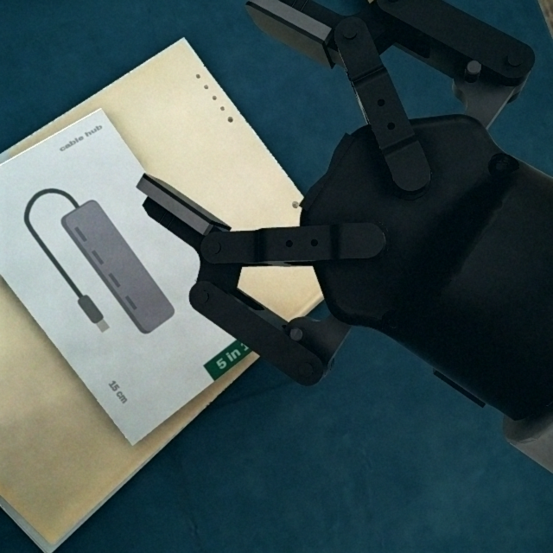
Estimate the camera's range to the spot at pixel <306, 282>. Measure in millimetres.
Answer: 404 mm
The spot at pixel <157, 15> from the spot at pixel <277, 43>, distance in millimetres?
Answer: 93 mm
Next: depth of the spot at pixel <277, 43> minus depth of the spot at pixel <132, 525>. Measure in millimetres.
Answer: 54 mm
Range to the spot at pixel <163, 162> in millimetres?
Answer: 372 mm
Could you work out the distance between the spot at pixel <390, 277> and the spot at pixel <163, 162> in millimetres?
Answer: 239 mm
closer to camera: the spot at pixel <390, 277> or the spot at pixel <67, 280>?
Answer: the spot at pixel <390, 277>
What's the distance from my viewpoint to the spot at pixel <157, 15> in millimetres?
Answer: 382 mm
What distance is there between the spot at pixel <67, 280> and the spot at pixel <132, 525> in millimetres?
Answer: 173 mm
